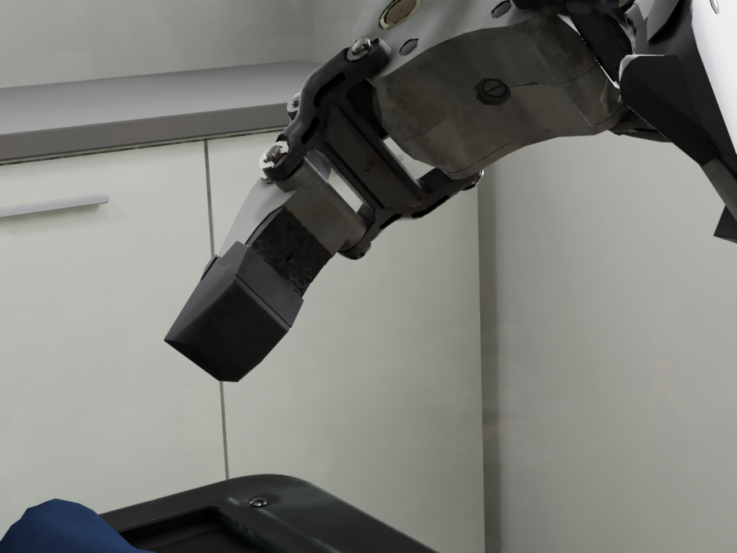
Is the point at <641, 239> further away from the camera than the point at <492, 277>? No
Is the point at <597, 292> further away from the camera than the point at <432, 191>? Yes
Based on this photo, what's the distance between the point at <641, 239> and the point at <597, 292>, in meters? ~0.13 m
